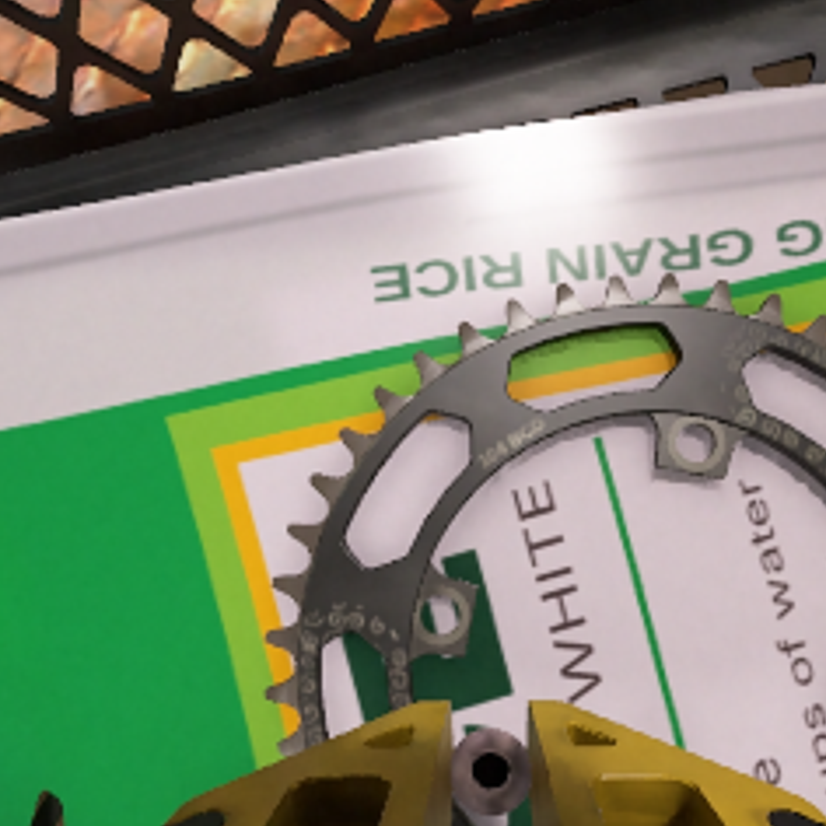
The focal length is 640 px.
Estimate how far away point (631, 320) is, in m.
0.145
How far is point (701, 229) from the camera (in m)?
0.148
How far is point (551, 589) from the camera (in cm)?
14.7
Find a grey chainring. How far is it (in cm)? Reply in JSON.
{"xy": [386, 607], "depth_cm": 14.1}
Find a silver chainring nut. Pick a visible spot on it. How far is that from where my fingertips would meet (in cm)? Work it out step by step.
Where the fingertips would meet: at (490, 729), depth ≈ 9.3 cm
Silver chainring nut: at (488, 768), depth ≈ 9.2 cm
Ahead = object depth − fingertip depth = 9.2 − 9.3 = -0.1 cm
Right of the fingertips ≈ 0.0 cm
Down from the fingertips ≈ 0.5 cm
Distance = √(ahead² + right² + down²) = √((-0.1)² + 0.0² + 0.5²) = 0.5 cm
